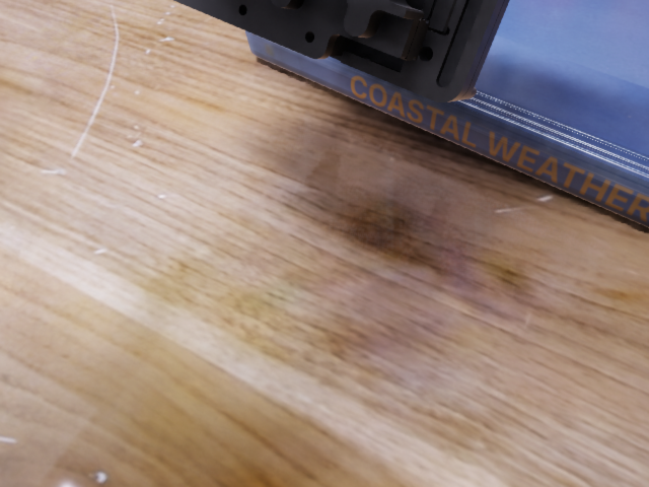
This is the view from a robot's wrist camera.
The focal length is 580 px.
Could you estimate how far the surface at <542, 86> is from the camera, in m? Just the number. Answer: 0.225
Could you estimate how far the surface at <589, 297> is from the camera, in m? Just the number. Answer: 0.195
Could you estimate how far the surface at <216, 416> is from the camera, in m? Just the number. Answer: 0.176
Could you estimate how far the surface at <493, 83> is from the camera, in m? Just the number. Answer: 0.227
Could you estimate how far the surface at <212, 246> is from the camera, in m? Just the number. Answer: 0.214
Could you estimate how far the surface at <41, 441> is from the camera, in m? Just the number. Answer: 0.173
